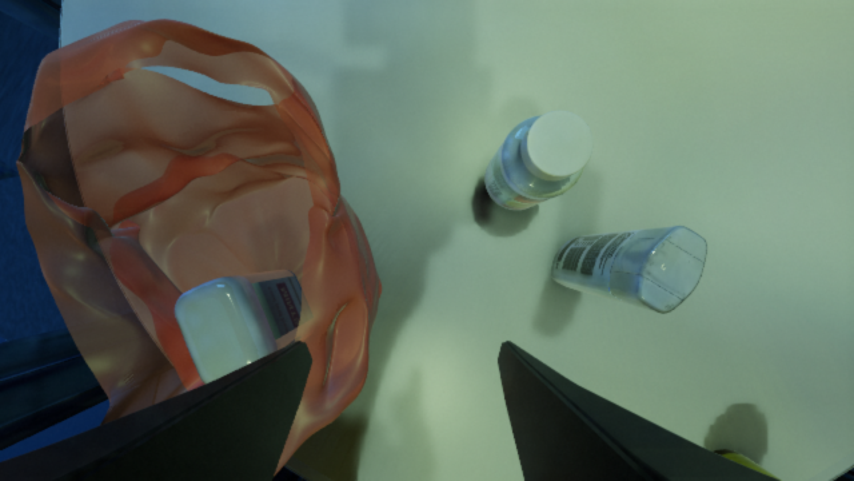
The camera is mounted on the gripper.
Question: How far ahead of the fingertips, along the gripper's axis, is the white container seen at (598, 254)? Tell me briefly.
Answer: 3.8 inches forward.

Question: How far ahead of the fingertips, along the gripper's axis, is the surface at (487, 334)? Tell me briefly.
Answer: 4.2 inches forward.

Question: How far ahead of the fingertips, along the gripper's axis, is the surface at (395, 405)? Tell me briefly.
Answer: 2.6 inches forward.

Question: How far ahead of the fingertips, along the gripper's axis, is the surface at (751, 231)? Tell me briefly.
Answer: 6.4 inches forward.

Question: Tell me the sideways distance I'd have to cover to line up with the white container seen at (598, 254). Tell me briefly.
Answer: Around 4.7 inches right.

Question: Tell me the sideways distance I'd have to cover to line up with the surface at (751, 231). Tell me briefly.
Answer: My estimate is 11.6 inches right.

Question: to reach the surface at (395, 405) do the jaws go right?
Answer: no

